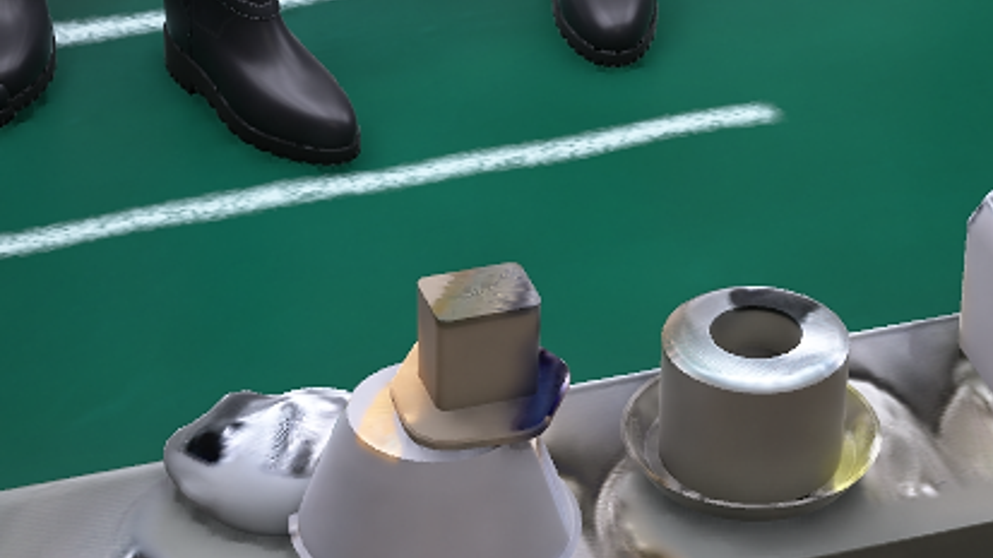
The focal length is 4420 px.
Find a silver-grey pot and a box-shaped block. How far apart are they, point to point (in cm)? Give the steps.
Silver-grey pot: at (729, 393), depth ≈ 315.1 cm
Box-shaped block: at (477, 374), depth ≈ 307.2 cm
Offset across the image ≈ 17.8 cm
Depth offset = 315.1 - 307.2 = 7.9 cm
Distance = √(offset across the image² + depth offset²) = √(17.8² + 7.9²) = 19.5 cm
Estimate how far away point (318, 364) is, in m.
3.384
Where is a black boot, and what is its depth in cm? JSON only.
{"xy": [215, 27], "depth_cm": 363.8}
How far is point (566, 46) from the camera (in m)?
3.778
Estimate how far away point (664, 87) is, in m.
3.727
